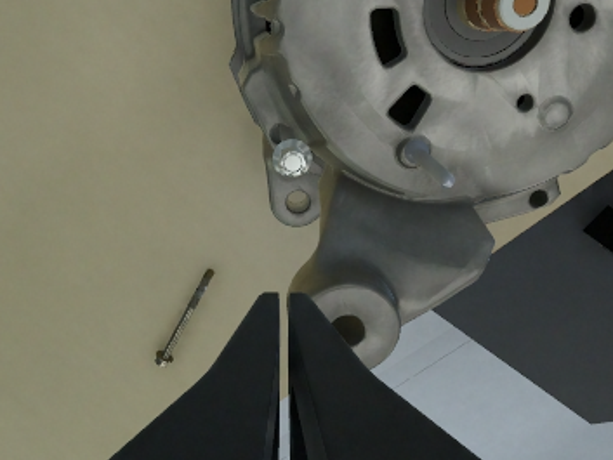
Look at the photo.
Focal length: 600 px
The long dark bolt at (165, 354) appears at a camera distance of 33.1 centimetres.
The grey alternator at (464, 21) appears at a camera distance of 15.9 centimetres.
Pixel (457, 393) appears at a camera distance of 129.5 centimetres.
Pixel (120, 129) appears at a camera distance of 28.9 centimetres.
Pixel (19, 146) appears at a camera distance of 28.7 centimetres.
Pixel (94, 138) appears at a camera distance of 28.9 centimetres.
